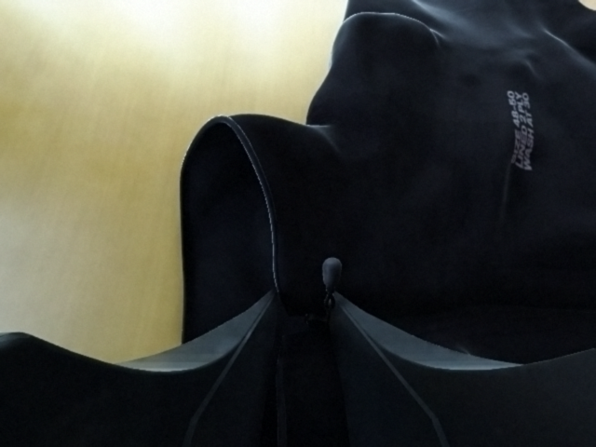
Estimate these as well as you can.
Q1. I want to know how far the surface at (313, 289) is from the camera.
A1. About 118 mm.

Q2. How far away from the viewer does the surface at (410, 71) sit?
A2. About 142 mm.

Q3. Could you check which is nearer to the camera, the surface at (317, 27) or the surface at (219, 162)?
A3. The surface at (219, 162).

Q4. Of the surface at (358, 84) and the surface at (255, 386), which one is farther from the camera?
A4. The surface at (358, 84).

Q5. I need to know: is the surface at (494, 207) over 230 mm from the camera?
A5. No.

